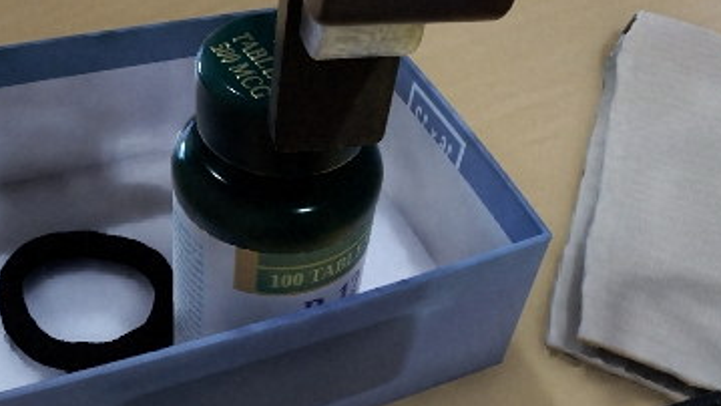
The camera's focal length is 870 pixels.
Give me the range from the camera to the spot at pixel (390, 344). 23.2 centimetres
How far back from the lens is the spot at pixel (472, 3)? 11.2 centimetres
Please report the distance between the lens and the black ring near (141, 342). 24.8 centimetres
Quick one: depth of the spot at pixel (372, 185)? 20.0 centimetres
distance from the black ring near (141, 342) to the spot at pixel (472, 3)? 16.9 centimetres
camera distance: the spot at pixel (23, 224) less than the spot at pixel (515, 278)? no
